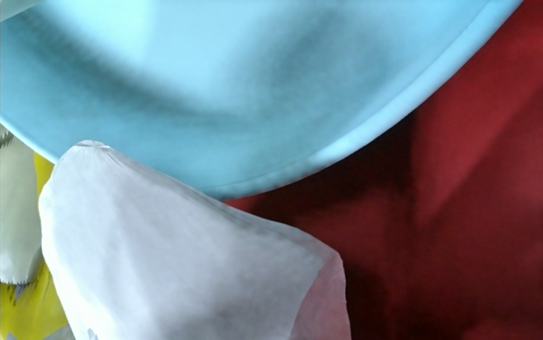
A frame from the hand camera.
The spot at pixel (18,59) or the spot at pixel (138,151): which one is farther away from the camera?
the spot at pixel (18,59)
Is it the case that the spot at pixel (227,216) is closer to the camera than the spot at pixel (347,246)?
yes
Going by depth from the camera, is the spot at pixel (299,120) the nearer one relative to the spot at pixel (269,209)?
yes
Please give distance of the spot at pixel (269,209) from the spot at pixel (281,105).
approximately 27 millimetres
